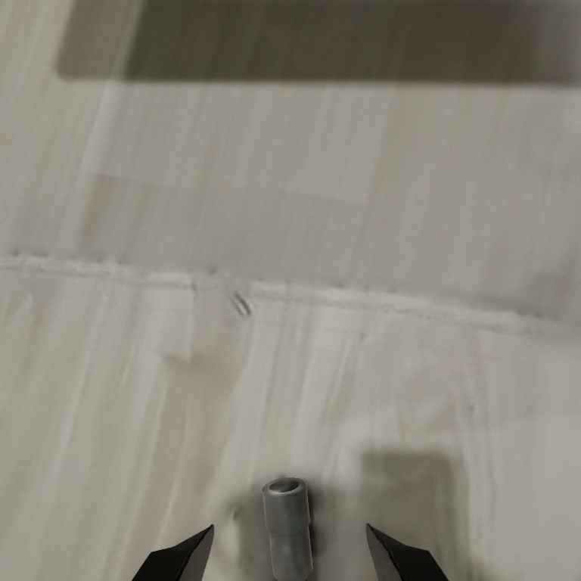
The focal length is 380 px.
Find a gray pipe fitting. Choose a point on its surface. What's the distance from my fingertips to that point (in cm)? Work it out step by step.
Where the fingertips would meet: pixel (290, 530), depth: about 14.3 cm
Gray pipe fitting: pixel (287, 548), depth: about 18.7 cm
Forward = object depth - fingertip depth = 18.7 - 14.3 = 4.4 cm
Right of the fingertips: about -0.2 cm
Down from the fingertips: about 3.7 cm
Total distance = sqrt(forward^2 + right^2 + down^2) = sqrt(4.4^2 + (-0.2)^2 + 3.7^2) = 5.8 cm
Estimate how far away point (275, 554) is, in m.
0.19
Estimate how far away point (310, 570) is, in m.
0.19
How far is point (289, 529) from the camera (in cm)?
18.7
